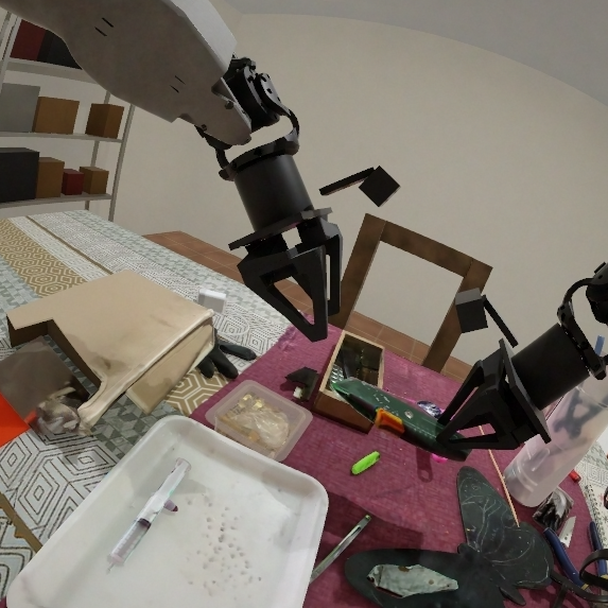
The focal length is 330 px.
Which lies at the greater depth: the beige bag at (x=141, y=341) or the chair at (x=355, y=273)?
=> The chair.
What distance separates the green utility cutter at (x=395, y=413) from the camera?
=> 11.5 in.
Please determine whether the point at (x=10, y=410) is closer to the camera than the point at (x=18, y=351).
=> Yes.
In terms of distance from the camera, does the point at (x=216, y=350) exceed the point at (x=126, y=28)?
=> Yes.
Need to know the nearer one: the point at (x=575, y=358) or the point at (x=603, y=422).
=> The point at (x=575, y=358).
